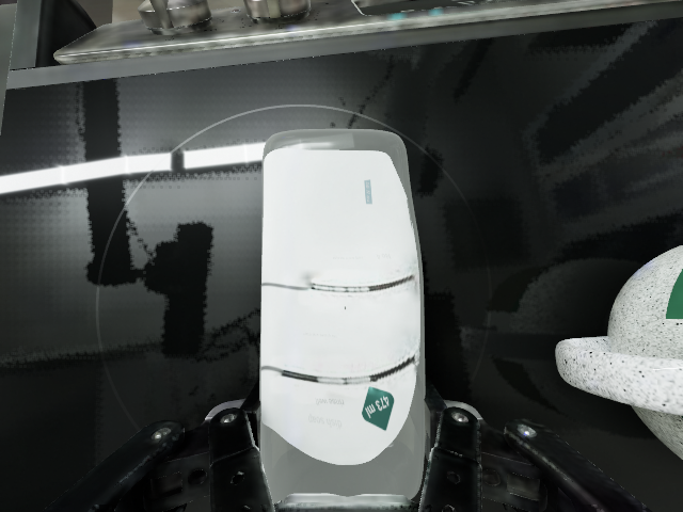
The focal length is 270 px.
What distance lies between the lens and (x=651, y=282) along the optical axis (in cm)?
12.2

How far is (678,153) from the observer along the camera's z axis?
0.17 metres

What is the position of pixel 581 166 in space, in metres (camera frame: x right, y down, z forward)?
(0.154, -0.057, 0.172)

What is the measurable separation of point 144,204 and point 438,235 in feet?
0.60

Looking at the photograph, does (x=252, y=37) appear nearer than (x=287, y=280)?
No

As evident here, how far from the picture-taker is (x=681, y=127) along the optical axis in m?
0.18

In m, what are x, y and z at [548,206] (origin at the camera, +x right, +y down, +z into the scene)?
(0.129, -0.031, 0.167)

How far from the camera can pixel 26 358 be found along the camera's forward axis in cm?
15.0

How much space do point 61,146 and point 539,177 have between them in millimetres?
310

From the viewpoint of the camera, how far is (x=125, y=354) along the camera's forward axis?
0.15m

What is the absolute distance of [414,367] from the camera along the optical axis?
0.10 meters

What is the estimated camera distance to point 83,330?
153 millimetres

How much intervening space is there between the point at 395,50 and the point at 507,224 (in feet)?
0.47

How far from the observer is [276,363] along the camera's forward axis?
9.9 centimetres

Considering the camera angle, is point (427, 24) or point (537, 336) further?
point (427, 24)

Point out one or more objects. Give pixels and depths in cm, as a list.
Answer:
- clear plastic bottle (356, 233): 11.1 cm

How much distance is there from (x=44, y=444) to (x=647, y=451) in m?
0.32

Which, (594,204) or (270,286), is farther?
(594,204)
